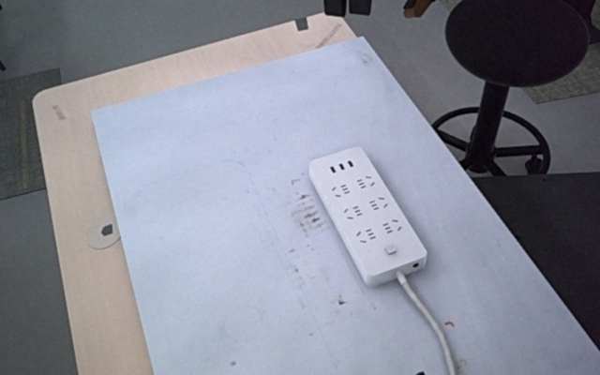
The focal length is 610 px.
the white power strip @ (337,179) depth estimate: 87.5 cm.
more remote of the round stool @ (544,47) and the spot at (343,174): The round stool @ (544,47).
the spot at (502,10)–the round stool @ (544,47) distance: 14.3 cm.
nearer the camera, the spot at (116,102) or the spot at (502,10): The spot at (116,102).
the spot at (343,174) / the spot at (534,45) distance: 65.4 cm.
